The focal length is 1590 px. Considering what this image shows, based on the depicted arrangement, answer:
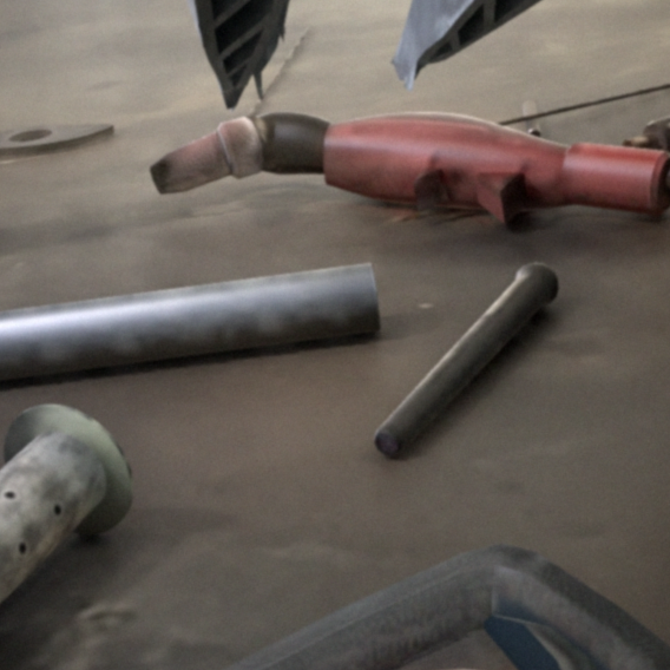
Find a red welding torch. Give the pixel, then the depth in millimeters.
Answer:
[409,163], 618 millimeters

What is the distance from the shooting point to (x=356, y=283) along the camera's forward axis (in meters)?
0.504

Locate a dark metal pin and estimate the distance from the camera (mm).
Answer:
(497,326), 480 mm

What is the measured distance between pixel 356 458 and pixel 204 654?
96 millimetres

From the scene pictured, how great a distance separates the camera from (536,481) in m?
0.407

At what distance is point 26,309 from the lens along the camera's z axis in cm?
51.0

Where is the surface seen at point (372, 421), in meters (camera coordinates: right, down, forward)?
(0.011, 0.025, 0.453)

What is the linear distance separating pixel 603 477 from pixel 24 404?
0.189 meters

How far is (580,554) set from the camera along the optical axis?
0.371 metres

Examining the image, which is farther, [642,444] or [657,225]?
[657,225]

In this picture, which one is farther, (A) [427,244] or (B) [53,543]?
(A) [427,244]

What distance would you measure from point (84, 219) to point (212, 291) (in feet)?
0.616

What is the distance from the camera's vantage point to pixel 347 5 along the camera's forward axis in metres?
1.085

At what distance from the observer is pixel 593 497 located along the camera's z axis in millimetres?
396

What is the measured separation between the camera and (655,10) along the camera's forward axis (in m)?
0.943

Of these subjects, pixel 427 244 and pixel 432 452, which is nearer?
pixel 432 452

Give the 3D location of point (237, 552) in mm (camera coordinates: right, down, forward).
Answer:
(-24, 53, 392)

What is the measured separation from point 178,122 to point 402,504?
0.458 metres

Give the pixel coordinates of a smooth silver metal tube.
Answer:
(262,300)

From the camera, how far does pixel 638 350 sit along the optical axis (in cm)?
47.7
